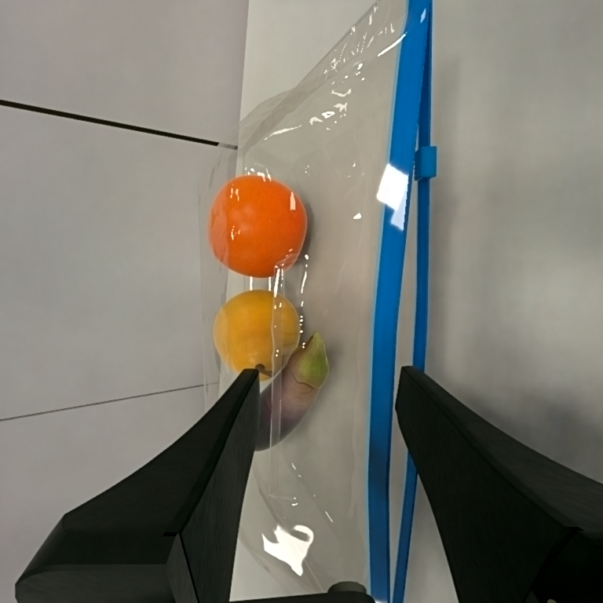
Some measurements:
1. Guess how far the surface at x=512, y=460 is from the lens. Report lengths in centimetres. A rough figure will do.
Its depth is about 6 centimetres.
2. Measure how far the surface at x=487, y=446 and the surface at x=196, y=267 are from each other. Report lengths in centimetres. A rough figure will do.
About 43 centimetres apart.
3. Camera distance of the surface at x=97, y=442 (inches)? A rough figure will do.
That's 20 inches.
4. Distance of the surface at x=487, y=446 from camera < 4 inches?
Yes.
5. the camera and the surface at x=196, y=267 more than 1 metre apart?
No.
